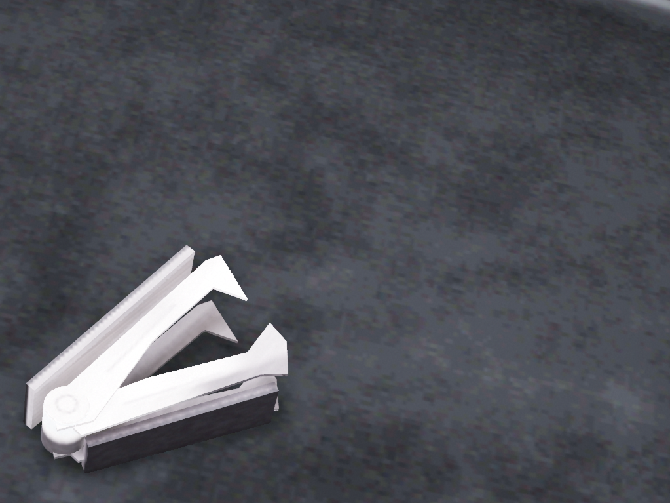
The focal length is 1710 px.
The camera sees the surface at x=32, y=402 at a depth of 0.37 m.
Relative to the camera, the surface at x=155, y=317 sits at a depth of 0.38 m.
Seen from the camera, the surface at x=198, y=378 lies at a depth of 0.38 m.
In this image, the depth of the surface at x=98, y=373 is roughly 0.37 m.
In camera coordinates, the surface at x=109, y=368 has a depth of 0.37 m.
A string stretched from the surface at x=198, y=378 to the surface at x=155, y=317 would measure 0.02 m.
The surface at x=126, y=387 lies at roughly 0.37 m from the camera.
